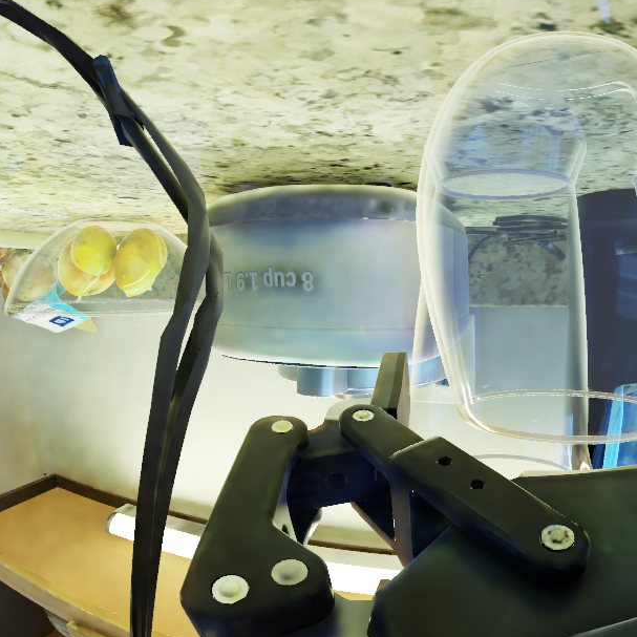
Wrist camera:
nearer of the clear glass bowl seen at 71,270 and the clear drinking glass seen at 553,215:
the clear drinking glass
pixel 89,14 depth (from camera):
10.4 cm
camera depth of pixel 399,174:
30.1 cm
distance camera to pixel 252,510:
8.6 cm
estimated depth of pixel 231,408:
76.1 cm
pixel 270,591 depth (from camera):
6.7 cm
